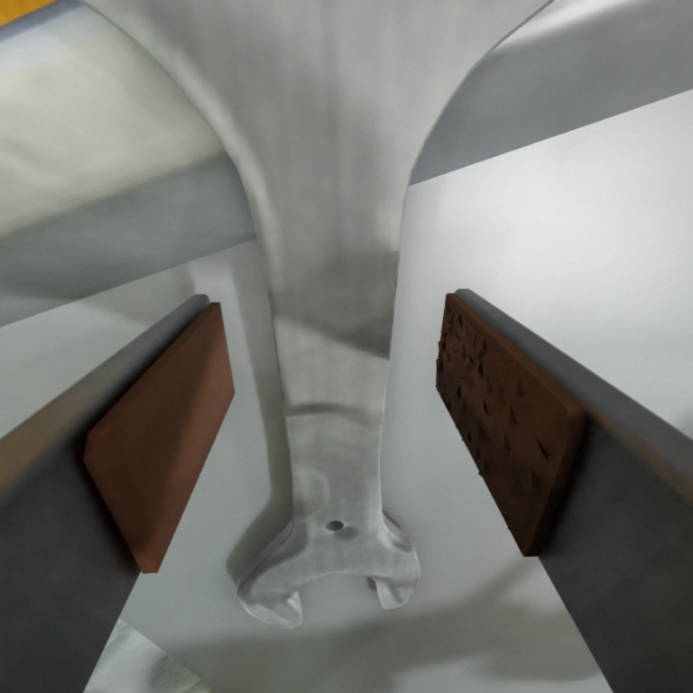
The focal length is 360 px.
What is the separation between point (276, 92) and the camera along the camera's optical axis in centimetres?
6.2

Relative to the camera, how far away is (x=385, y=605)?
0.617ft

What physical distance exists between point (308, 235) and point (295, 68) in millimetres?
28

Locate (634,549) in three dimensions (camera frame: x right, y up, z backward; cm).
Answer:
(2.8, -2.0, -3.5)

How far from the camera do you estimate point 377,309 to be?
0.287 ft

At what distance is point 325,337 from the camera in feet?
0.298

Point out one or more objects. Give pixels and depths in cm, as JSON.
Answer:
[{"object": "large open-ended wrench", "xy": [351, 90], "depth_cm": 6.2}]

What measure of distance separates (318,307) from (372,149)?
35 millimetres

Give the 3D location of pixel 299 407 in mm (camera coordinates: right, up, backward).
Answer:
(-14, -17, -104)

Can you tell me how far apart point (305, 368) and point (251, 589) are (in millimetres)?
131

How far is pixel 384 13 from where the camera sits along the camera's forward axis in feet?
0.187

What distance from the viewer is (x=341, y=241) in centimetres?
7.7

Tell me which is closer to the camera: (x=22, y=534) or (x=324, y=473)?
(x=22, y=534)

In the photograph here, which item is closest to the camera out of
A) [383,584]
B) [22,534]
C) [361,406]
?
[22,534]

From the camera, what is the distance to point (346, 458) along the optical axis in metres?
0.118

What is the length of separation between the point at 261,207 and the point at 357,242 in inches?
0.82

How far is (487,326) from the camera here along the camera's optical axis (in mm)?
64

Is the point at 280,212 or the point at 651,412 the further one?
the point at 280,212
